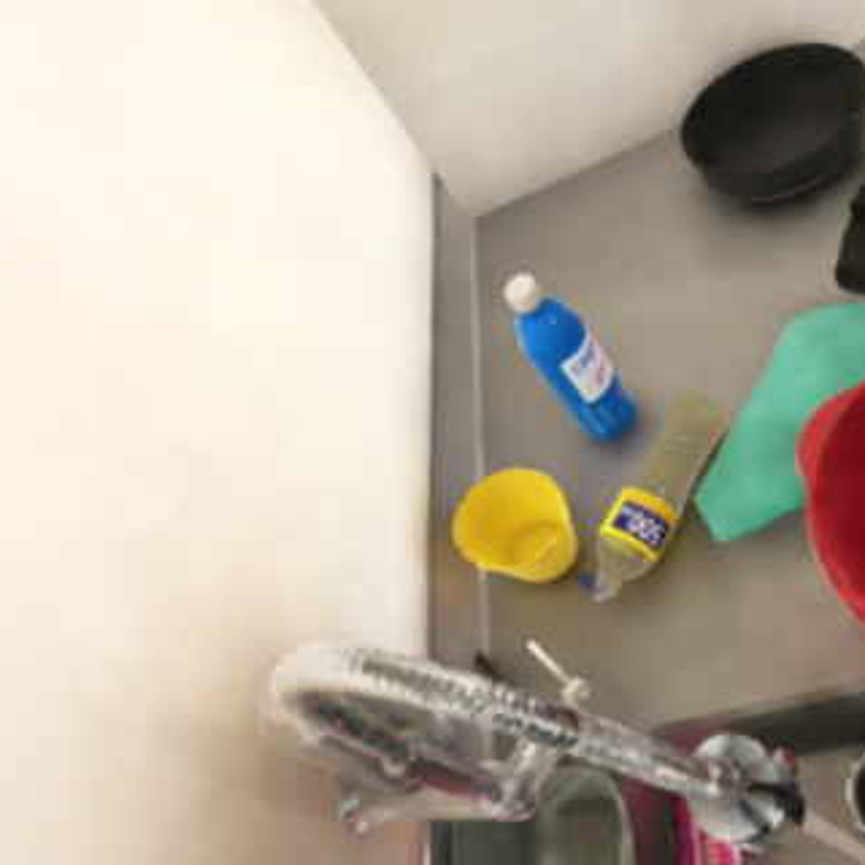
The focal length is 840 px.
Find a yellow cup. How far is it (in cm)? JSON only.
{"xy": [531, 512], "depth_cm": 86.3}
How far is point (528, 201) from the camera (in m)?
1.187
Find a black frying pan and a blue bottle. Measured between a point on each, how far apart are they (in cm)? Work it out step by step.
Black frying pan: pixel (779, 141), depth ≈ 101.6 cm
Blue bottle: pixel (593, 409), depth ≈ 84.5 cm
Offset in the image plane ≈ 40.5 cm
Depth offset = 101.6 - 84.5 = 17.1 cm
Total distance = √(offset in the image plane² + depth offset²) = √(40.5² + 17.1²) = 44.0 cm
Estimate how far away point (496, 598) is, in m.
0.849
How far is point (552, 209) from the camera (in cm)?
115.1
